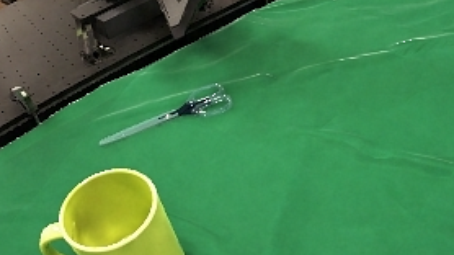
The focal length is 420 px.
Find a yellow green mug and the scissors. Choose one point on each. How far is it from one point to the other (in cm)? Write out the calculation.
Yellow green mug: at (129, 211), depth ≈ 36.7 cm
Scissors: at (182, 110), depth ≈ 54.6 cm
Offset in the image plane ≈ 8.4 cm
Depth offset = 54.6 - 36.7 = 17.9 cm
Straight-line distance = √(offset in the image plane² + depth offset²) = √(8.4² + 17.9²) = 19.8 cm
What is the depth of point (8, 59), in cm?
72.9
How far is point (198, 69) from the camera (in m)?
0.632
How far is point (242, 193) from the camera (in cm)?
42.7
